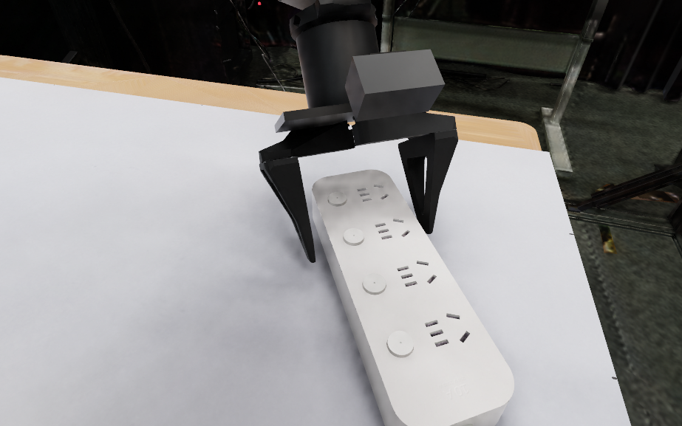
Prompt: Please tell me the depth of the white power strip located at (374, 244) as seen from the camera. Roughly is fine. Say it as you would aloud.
Response: eleven inches

Prompt: Please determine whether the spot at pixel (211, 24) is closer to the camera than the spot at pixel (80, 388).
Response: no

Prompt: The spot at pixel (505, 133) and the spot at pixel (322, 76): which is further from the camera?
Response: the spot at pixel (505, 133)

Prompt: Can you see whether the spot at pixel (600, 227) or the spot at pixel (601, 320) is farther from the camera?
Response: the spot at pixel (600, 227)

Prompt: What's the as-the-crow-flies distance from the spot at pixel (322, 76) to the white power strip located at (374, 244)? Roughly is fine. Say it as you would aloud.
Response: five inches

Prompt: Estimate the camera's range to the spot at pixel (574, 307). Roughly is fine. Say it as you would aloud.
Response: eleven inches

Prompt: If you measured straight from the spot at pixel (505, 133) to the spot at pixel (574, 307) with a ruler, what would you get? Roughly is fine. Say it as you would aloud.
Response: ten inches

